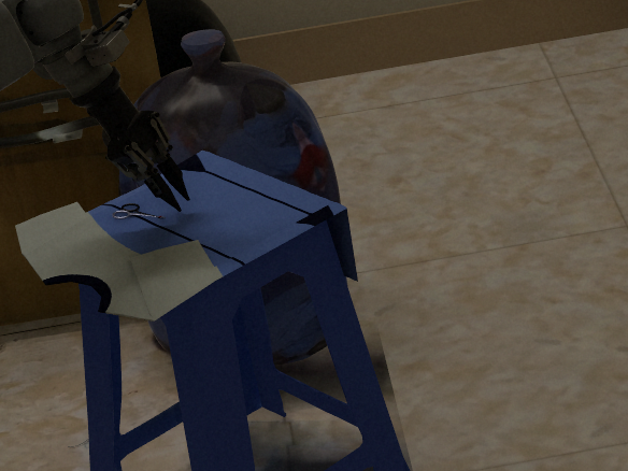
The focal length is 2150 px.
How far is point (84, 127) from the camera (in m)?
3.310
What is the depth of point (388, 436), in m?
2.929
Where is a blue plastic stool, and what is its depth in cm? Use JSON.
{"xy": [220, 368], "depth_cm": 269.8}
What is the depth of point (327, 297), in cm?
280.1
